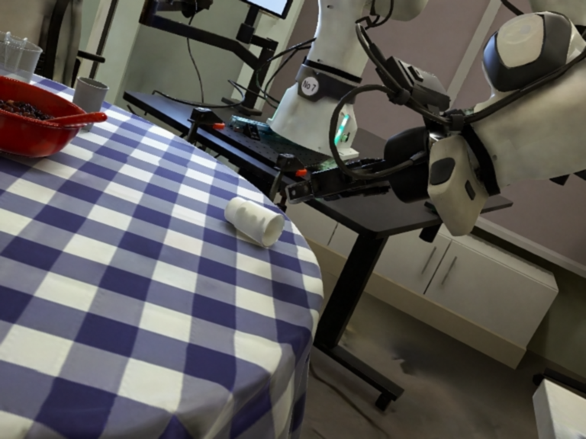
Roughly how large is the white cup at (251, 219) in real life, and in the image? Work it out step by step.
Actual span ≈ 7.6 cm
Edge pixels: (225, 207), (280, 234)
Apparent span = √((280 − 225)² + (234 − 207)²) = 61 px
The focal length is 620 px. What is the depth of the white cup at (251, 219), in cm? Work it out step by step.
Depth = focal length × actual span ÷ apparent span = 620 × 7.6 ÷ 61 = 77.2 cm
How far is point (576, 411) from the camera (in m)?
0.67
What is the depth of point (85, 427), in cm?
36.4
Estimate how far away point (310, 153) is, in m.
1.32
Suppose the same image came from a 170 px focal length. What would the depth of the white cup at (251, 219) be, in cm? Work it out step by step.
Depth = focal length × actual span ÷ apparent span = 170 × 7.6 ÷ 61 = 21.2 cm
